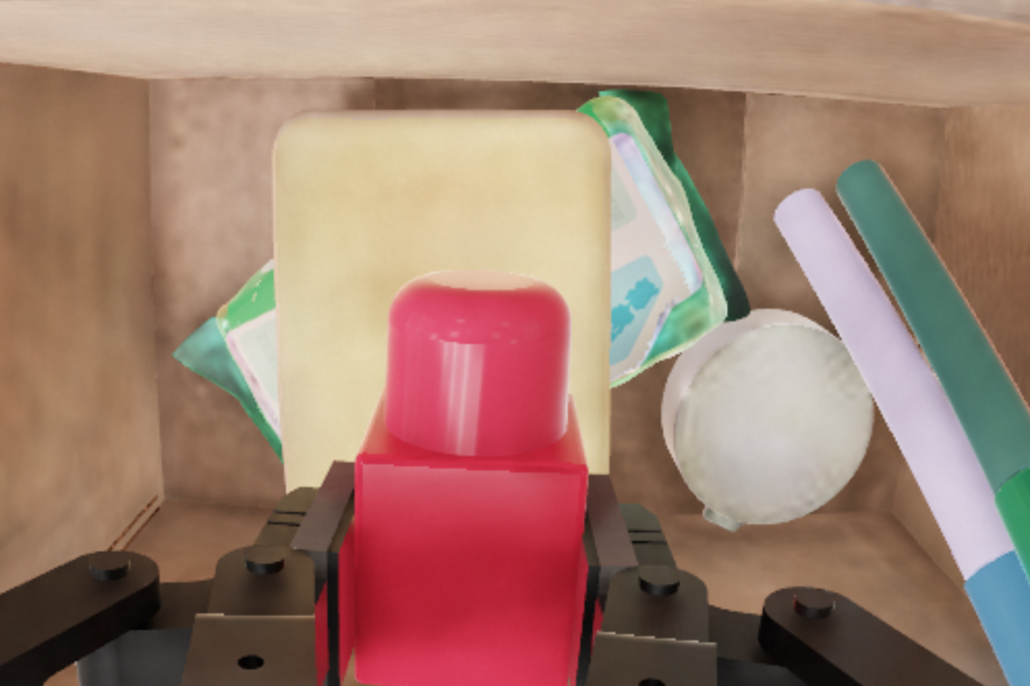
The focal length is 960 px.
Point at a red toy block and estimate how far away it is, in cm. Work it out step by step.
Location: (444, 608)
Edges: (354, 481), (588, 481)
Span in the image = 588 - 354 = 234 px
True span ~ 3.1 cm
Depth = focal length * true span / span in the image = 960 * 3.1 / 234 = 12.7 cm
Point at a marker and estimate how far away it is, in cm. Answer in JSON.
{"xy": [840, 276], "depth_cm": 21.9}
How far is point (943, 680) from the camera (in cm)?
8.5
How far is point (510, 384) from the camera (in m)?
0.13
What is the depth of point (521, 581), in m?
0.13
